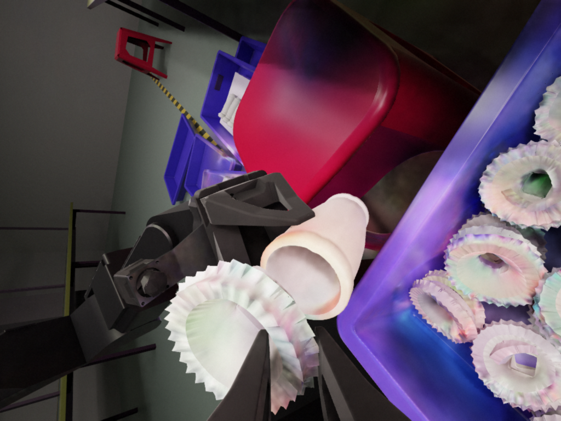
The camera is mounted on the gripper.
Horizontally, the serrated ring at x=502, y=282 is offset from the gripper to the right.
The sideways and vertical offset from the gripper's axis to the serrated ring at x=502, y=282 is 184mm right and 55mm down.
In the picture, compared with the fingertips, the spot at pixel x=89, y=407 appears lower.
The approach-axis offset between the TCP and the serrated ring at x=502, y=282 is 103mm.
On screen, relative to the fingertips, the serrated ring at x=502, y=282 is higher.
